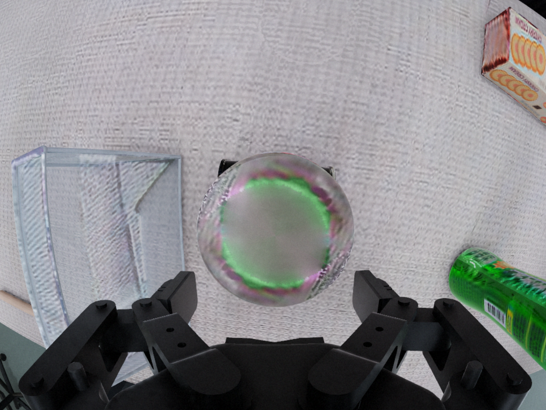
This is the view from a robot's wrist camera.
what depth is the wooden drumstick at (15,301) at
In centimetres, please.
about 26.8 centimetres
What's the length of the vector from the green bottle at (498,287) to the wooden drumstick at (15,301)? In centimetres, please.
about 60.1 centimetres
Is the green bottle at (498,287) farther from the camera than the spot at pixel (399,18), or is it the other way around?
the spot at pixel (399,18)
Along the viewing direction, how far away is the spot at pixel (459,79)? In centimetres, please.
about 23.4 centimetres
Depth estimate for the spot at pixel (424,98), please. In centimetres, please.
about 23.9 centimetres
